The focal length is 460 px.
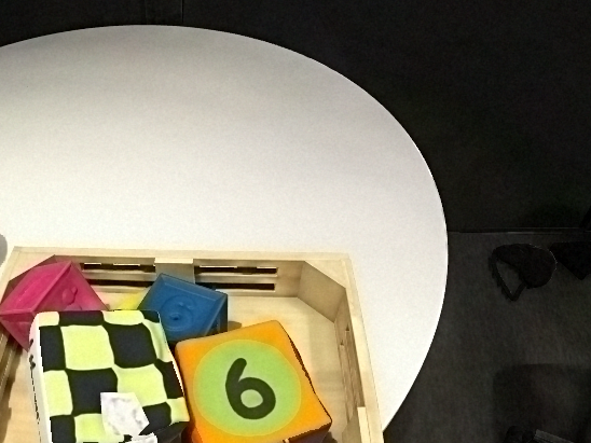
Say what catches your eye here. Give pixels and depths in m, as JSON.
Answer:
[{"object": "checkered cube", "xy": [121, 370], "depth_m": 0.216}, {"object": "orange number cube", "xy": [273, 405], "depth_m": 0.238}]

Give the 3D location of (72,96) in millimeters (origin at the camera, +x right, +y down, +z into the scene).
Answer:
(-337, -197, 636)

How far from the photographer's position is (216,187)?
0.503 metres

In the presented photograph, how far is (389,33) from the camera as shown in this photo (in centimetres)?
106.8

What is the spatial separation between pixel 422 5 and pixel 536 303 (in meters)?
1.003

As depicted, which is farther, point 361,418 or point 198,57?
point 198,57

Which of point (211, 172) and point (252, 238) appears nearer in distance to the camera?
point (252, 238)

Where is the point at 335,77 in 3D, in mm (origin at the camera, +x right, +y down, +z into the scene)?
(71, -240, 748)

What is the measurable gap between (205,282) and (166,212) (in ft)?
0.374

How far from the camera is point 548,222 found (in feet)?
5.354

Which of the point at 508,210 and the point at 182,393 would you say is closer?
the point at 182,393

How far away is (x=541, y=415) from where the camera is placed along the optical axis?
109.8 cm

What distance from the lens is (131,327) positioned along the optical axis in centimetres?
23.7

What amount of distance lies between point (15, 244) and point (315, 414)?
34.9cm

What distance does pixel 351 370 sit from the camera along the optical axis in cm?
31.7

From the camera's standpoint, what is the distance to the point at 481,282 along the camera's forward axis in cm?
144.2

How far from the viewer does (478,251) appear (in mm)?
1549

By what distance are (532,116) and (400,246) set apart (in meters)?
1.091
